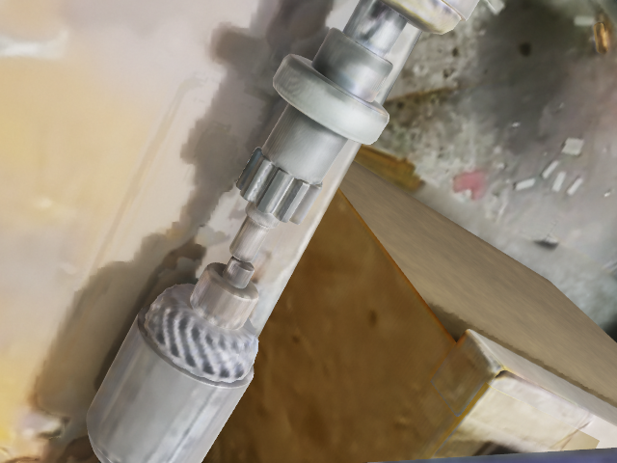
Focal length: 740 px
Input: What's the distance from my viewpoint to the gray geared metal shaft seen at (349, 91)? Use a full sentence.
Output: The gray geared metal shaft seen at (349, 91) appears at a camera distance of 247 millimetres.
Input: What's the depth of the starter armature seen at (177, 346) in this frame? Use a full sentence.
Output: Seen from the camera, the starter armature seen at (177, 346) lies at a depth of 268 millimetres.
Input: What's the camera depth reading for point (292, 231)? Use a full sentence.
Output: Along the camera's viewing axis, point (292, 231) is 312 millimetres out.
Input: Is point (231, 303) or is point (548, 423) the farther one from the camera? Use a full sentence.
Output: Of point (231, 303) and point (548, 423), the camera is farther from point (548, 423).
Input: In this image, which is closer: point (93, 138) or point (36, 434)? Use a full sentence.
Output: Between point (93, 138) and point (36, 434), the lens is nearest to point (93, 138).
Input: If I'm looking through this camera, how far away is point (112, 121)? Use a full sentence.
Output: Judging by eye, point (112, 121) is 269 millimetres from the camera.
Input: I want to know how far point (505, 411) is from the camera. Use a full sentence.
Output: Point (505, 411) has a depth from the camera of 398 millimetres.
